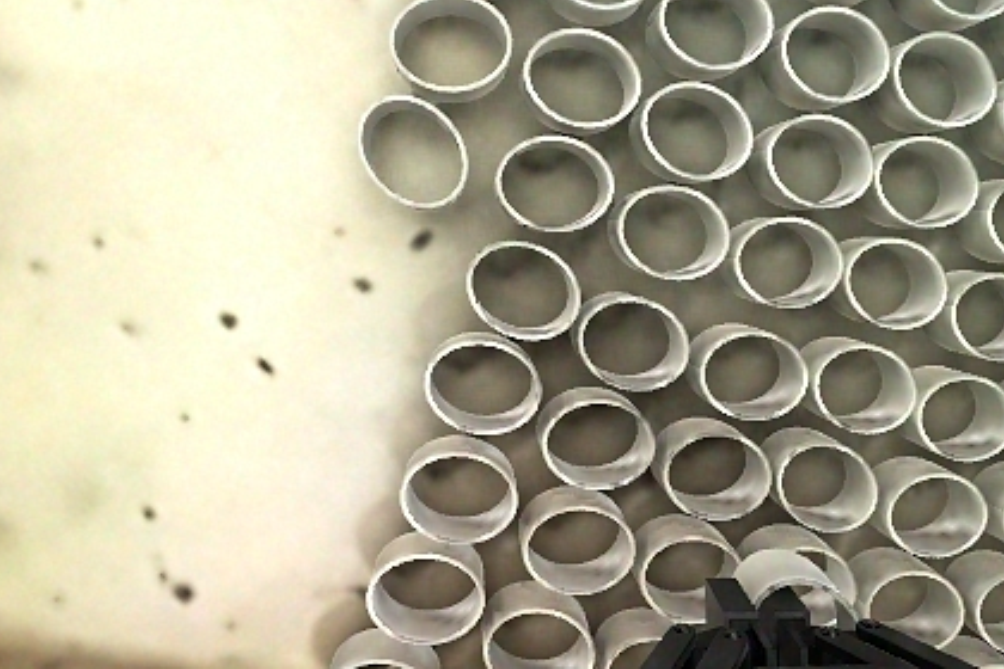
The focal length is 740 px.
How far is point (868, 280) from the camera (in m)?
0.245
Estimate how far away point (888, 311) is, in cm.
24.7
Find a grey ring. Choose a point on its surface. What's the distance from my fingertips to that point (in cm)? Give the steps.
Where the fingertips would meet: pixel (740, 607), depth ≈ 18.9 cm
Grey ring: pixel (381, 103), depth ≈ 20.5 cm
Forward = object depth - fingertip depth = 20.5 - 18.9 = 1.6 cm
Right of the fingertips ≈ -9.6 cm
Down from the fingertips ≈ -13.3 cm
Straight-line distance = √(forward² + right² + down²) = √(1.6² + (-9.6)² + (-13.3)²) = 16.5 cm
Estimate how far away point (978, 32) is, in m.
0.243
